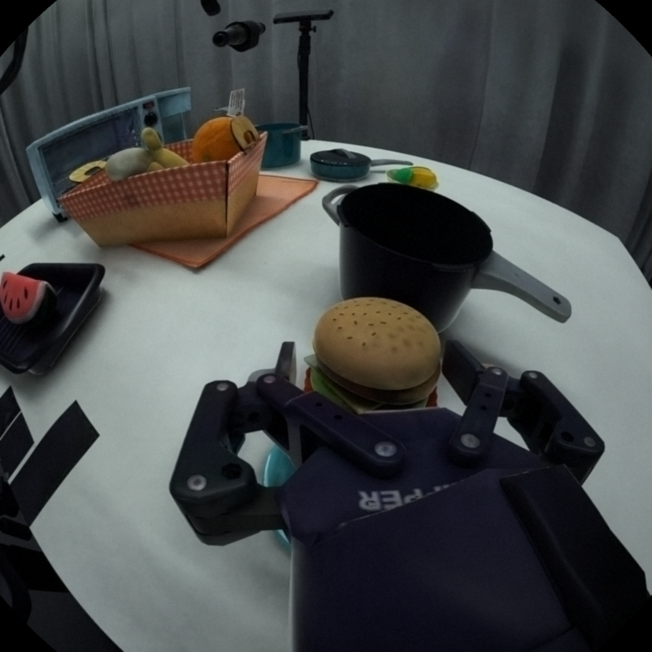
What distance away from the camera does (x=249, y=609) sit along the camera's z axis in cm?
9.5

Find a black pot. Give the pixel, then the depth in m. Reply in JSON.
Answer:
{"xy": [400, 265], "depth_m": 0.162}

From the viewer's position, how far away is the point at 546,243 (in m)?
0.36

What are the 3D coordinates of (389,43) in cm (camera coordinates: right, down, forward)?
(16.9, -74.6, 49.7)

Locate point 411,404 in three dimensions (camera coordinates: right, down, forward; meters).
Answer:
(0.045, 0.041, 0.144)

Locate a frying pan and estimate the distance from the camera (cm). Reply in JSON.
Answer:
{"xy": [333, 171], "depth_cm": 44.6}

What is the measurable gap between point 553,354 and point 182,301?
1.151 ft

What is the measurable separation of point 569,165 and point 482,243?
2.388 feet

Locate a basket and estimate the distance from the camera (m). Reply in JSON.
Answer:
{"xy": [181, 214], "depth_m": 0.288}

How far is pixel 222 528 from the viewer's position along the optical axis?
6.4 centimetres

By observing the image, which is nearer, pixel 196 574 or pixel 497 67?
pixel 196 574

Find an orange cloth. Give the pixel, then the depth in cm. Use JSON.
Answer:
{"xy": [288, 193], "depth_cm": 41.6}

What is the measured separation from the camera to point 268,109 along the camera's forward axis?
0.88 m

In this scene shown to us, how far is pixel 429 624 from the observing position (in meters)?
0.02

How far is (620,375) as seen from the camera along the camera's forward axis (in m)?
0.19

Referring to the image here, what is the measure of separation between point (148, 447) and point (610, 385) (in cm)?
39.6

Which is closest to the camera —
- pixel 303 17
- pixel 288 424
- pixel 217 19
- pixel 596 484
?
pixel 288 424

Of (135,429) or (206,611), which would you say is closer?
(206,611)

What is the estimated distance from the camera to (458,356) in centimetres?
14.2

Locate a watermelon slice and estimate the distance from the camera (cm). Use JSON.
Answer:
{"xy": [27, 310], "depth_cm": 19.0}

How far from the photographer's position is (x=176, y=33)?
776 mm

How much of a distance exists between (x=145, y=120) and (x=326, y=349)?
2.396 feet
